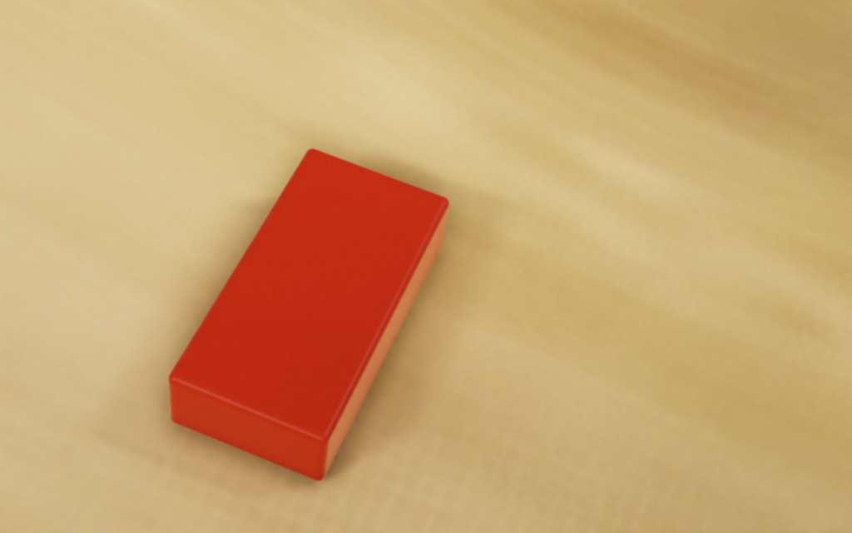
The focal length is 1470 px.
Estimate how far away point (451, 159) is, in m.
0.310
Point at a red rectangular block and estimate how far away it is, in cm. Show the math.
Position in the image: (317, 331)
Edges: (233, 271), (388, 350)
Size in pixels = √((388 − 233)² + (350 − 271)²) = 174 px
Physical size ≈ 3.2 cm
Depth = focal length × physical size / size in pixels = 1470 × 3.2 / 174 = 27.0 cm
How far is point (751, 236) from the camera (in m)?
0.306
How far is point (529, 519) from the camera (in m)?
0.260
